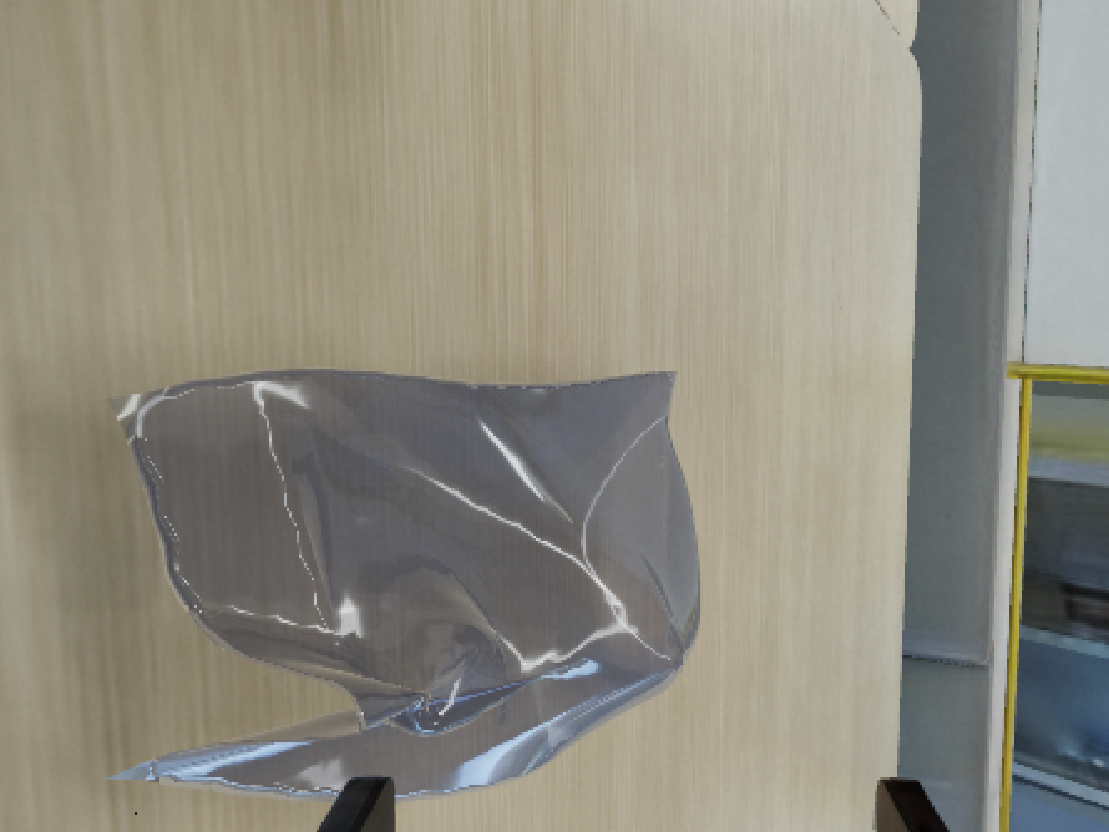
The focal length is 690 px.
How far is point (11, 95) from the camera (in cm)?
11.7
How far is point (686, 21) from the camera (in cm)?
30.9
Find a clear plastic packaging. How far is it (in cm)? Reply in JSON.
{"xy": [449, 569], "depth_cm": 14.1}
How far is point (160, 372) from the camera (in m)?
0.14
